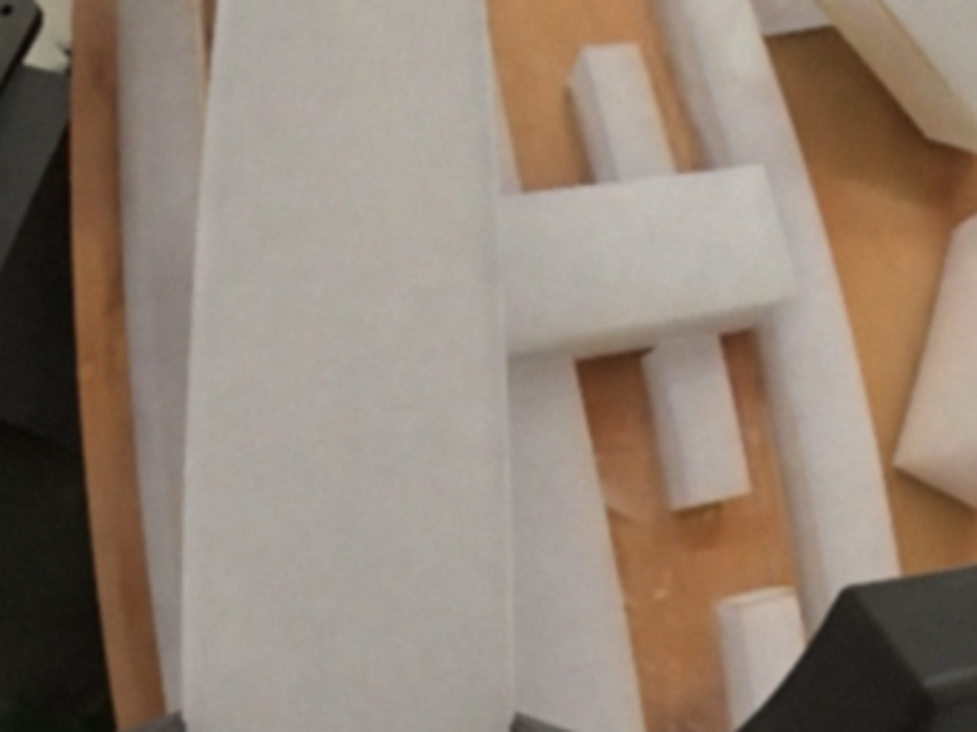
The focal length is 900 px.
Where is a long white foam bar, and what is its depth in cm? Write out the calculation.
Position in the image: (394, 354)
Edges: (197, 223), (498, 223)
Span in pixels = 498 − 197 = 301 px
True span ≈ 5.0 cm
Depth = focal length × true span / span in pixels = 900 × 5.0 / 301 = 15.0 cm
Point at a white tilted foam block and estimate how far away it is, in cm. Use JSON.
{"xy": [947, 41], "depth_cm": 29.3}
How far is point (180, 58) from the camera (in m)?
0.328
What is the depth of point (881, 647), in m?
0.042
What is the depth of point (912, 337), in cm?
33.0
